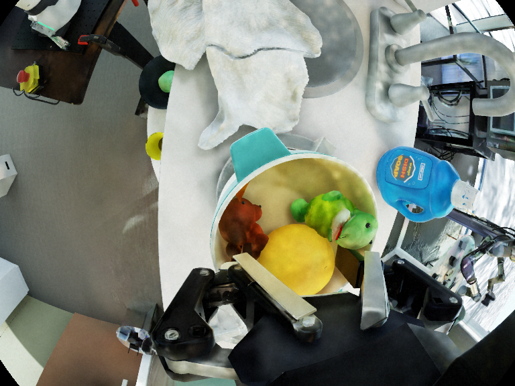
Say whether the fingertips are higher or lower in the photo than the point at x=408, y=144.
Lower.

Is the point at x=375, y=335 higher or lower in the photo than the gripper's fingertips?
Lower.

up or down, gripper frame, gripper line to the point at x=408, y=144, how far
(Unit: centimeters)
Up by 10.1cm.

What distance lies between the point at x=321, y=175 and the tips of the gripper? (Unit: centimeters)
Approx. 7.1cm.

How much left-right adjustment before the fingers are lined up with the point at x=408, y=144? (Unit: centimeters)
Right by 17.0cm.

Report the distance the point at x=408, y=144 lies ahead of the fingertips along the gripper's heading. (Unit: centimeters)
Approx. 7.3cm.

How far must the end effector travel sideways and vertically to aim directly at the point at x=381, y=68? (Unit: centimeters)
Right by 10.8cm, up by 18.2cm.

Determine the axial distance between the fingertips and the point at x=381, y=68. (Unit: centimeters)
Approx. 3.8cm.

